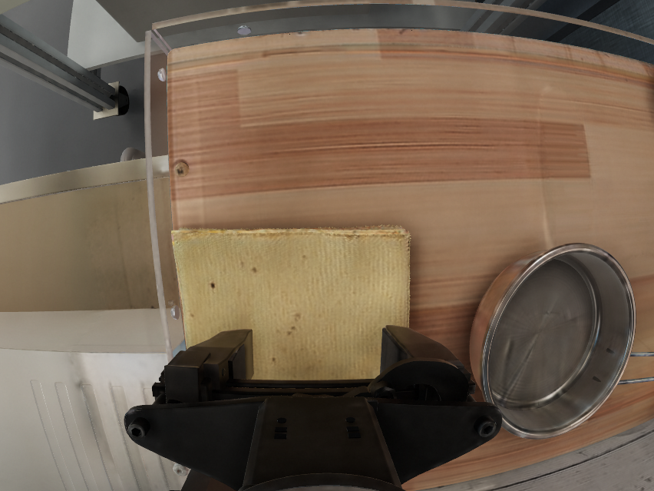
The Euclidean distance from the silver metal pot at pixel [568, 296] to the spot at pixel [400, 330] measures 11 centimetres.
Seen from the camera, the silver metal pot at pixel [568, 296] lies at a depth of 18 centimetres.
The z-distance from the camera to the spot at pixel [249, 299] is 17 centimetres.
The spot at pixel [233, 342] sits 13 centimetres from the camera.
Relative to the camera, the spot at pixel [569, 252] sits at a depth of 15 centimetres.
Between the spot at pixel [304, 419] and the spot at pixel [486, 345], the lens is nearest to the spot at pixel [304, 419].
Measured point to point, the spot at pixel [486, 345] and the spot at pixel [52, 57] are 56 centimetres apart.
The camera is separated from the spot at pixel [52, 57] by 38 centimetres.
